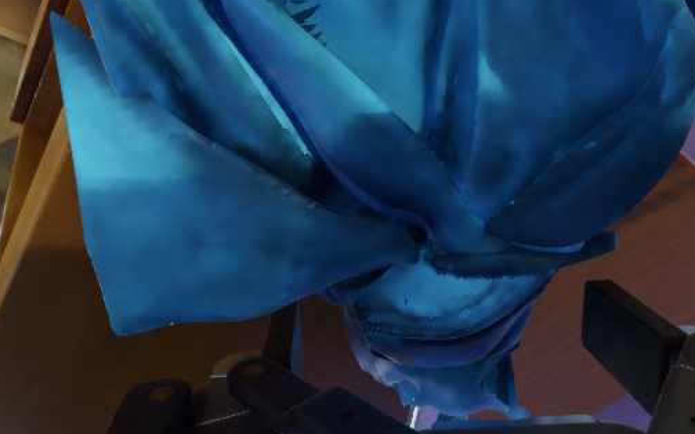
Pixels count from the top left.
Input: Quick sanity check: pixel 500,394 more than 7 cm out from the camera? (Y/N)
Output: Y.
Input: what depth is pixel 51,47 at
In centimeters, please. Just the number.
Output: 47.2
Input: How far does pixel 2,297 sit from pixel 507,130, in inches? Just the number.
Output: 5.7
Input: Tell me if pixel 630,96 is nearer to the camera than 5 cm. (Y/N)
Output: N.
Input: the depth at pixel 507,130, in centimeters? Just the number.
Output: 8.1
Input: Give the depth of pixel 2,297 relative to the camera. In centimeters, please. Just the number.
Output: 14.6
